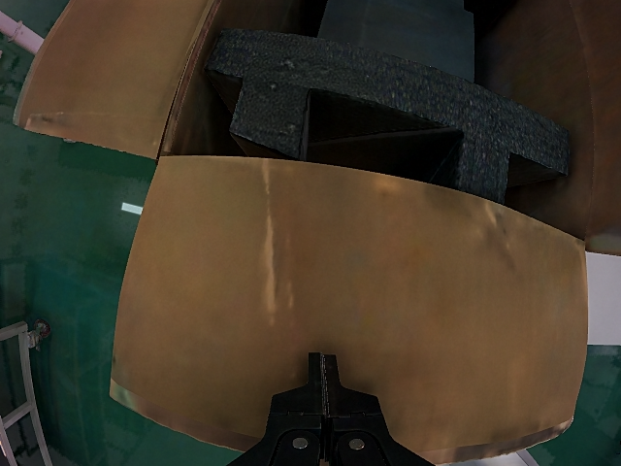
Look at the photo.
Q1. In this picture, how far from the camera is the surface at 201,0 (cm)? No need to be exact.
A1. Close to 14 cm.

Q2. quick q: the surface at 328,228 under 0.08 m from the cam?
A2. no

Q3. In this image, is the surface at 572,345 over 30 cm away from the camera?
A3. no

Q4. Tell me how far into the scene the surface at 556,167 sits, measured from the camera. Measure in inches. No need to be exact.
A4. That's 6 in.

